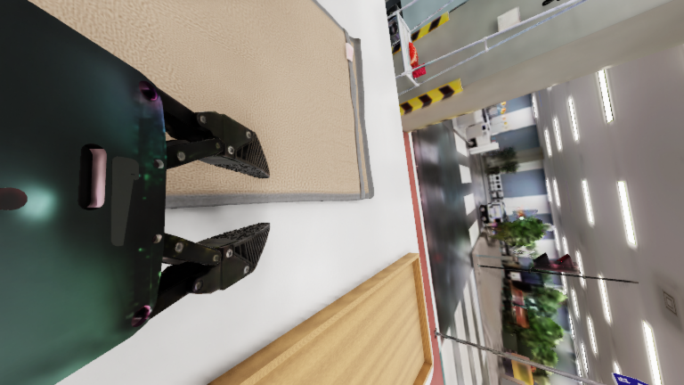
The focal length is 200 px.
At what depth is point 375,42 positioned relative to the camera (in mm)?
493

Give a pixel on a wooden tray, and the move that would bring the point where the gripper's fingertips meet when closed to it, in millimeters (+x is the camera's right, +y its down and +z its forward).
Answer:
[255,368], offset (-3, 151, -18)

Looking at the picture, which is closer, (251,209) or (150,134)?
(150,134)

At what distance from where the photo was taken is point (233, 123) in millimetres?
126

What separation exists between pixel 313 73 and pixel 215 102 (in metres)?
0.17

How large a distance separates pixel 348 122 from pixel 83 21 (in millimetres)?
283

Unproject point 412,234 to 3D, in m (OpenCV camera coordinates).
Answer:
(0.187, 0.112, 0.526)

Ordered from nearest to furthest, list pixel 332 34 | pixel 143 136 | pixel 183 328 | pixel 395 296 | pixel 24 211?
1. pixel 24 211
2. pixel 143 136
3. pixel 183 328
4. pixel 332 34
5. pixel 395 296

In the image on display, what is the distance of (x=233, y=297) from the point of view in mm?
191

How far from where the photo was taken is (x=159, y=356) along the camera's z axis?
14.9cm

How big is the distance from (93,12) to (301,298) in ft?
1.00

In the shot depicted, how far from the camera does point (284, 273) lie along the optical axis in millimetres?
234

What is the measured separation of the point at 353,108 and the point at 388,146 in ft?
0.51

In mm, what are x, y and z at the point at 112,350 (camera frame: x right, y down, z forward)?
(-153, 106, 133)

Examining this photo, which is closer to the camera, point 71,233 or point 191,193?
point 71,233

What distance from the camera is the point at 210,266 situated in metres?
0.11

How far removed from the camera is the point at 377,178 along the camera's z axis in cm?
42.1

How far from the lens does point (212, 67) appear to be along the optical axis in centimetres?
19.4
